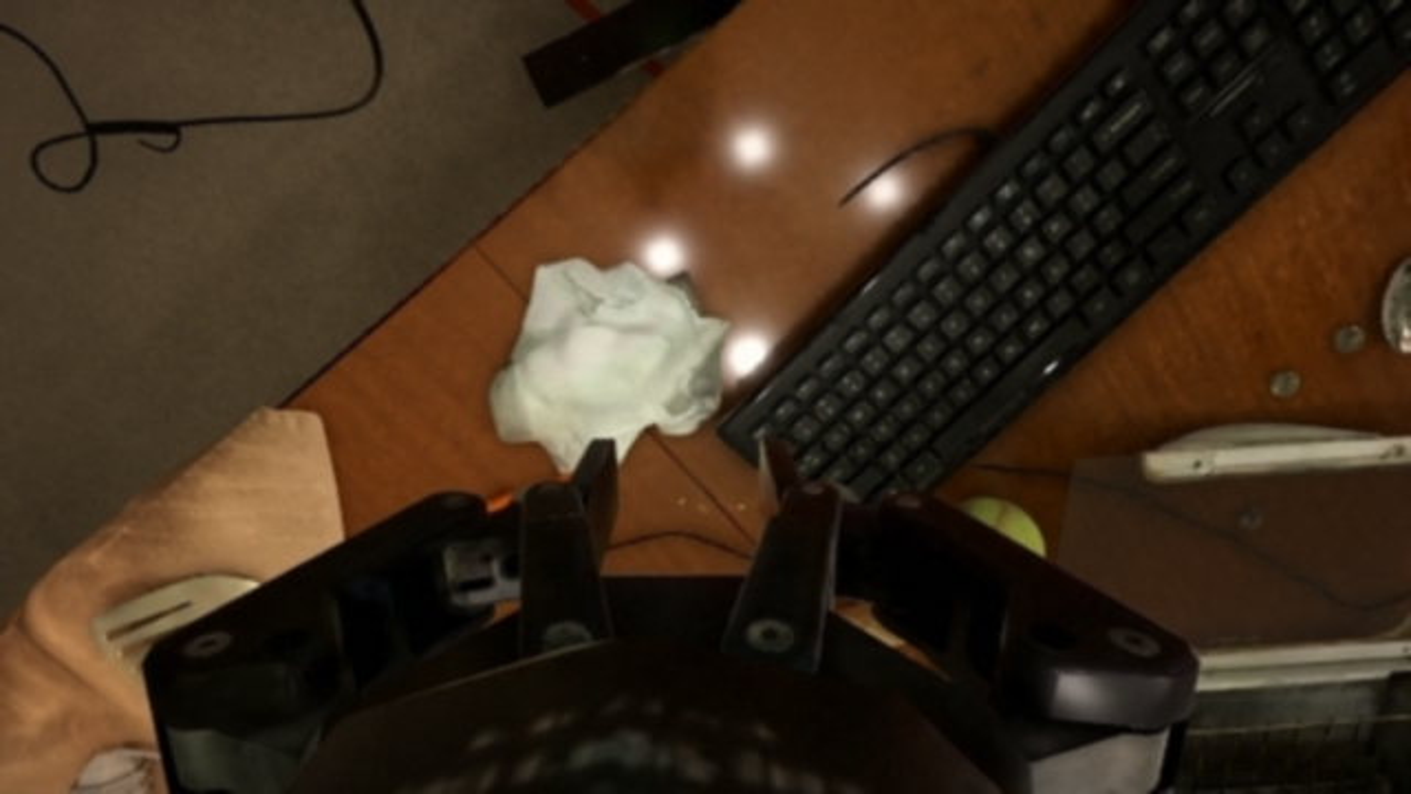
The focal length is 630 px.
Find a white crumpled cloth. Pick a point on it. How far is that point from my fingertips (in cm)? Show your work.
Where the fingertips would meet: at (688, 470), depth ≈ 18.0 cm
White crumpled cloth: at (633, 356), depth ≈ 38.0 cm
Forward = object depth - fingertip depth = 38.0 - 18.0 = 20.0 cm
Right of the fingertips ≈ -3.8 cm
Down from the fingertips ≈ -4.6 cm
Straight-line distance = sqrt(forward^2 + right^2 + down^2) = sqrt(20.0^2 + (-3.8)^2 + (-4.6)^2) = 20.9 cm
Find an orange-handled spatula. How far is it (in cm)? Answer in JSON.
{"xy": [201, 598], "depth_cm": 40.5}
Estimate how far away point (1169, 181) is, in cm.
35.6
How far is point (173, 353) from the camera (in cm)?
114.0
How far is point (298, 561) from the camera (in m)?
0.417
